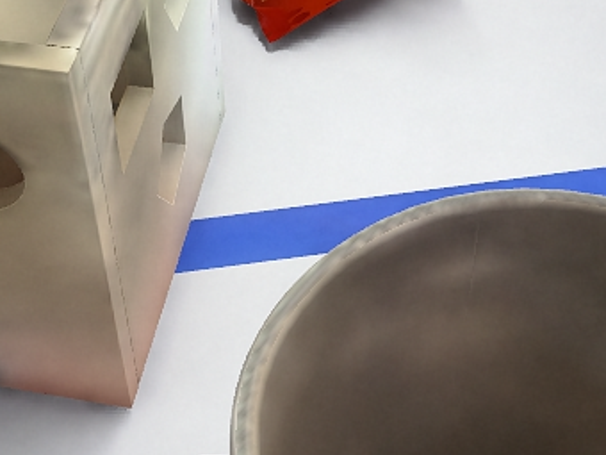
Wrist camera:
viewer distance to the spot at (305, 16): 0.516 metres.
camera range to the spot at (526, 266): 0.176 metres.
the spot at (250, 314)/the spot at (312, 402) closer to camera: The spot at (312, 402).
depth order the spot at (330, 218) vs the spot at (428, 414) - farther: The spot at (330, 218).
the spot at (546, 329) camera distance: 0.183 metres.
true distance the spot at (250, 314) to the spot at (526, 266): 0.257 metres.
